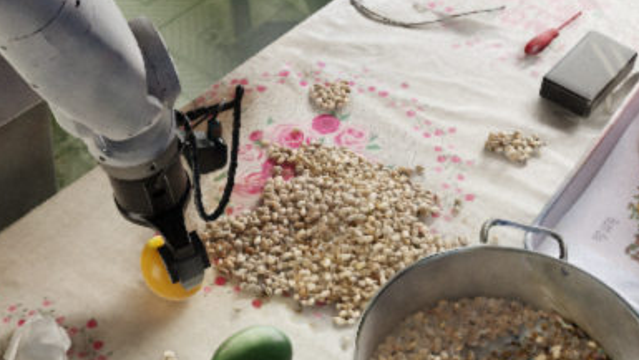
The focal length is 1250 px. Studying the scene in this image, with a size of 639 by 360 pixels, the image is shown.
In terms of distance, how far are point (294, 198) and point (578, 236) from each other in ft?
1.027

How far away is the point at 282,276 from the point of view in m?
1.308

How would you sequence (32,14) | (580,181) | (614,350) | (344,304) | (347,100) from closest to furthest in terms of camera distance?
(32,14) < (614,350) < (344,304) < (580,181) < (347,100)

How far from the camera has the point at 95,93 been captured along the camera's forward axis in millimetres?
955

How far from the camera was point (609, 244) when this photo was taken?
1.372 meters

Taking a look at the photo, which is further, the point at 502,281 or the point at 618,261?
the point at 618,261

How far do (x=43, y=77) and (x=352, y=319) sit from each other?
0.484 m

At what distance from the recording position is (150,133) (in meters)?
1.094

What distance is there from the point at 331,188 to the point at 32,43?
1.806 ft

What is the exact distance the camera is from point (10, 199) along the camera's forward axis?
4.560ft

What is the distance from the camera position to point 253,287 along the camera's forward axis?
1.298m

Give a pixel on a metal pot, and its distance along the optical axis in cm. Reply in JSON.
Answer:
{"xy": [480, 267], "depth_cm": 122.2}

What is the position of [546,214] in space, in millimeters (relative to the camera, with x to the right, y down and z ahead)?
(242, 37, 1336)

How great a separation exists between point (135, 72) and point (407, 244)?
46.5 centimetres

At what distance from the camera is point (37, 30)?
33.98 inches

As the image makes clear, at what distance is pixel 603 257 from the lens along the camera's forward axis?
135.3 centimetres

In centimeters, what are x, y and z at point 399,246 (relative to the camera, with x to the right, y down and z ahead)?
(8.4, 7.0, 132.5)

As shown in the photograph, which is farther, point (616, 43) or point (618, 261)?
point (616, 43)
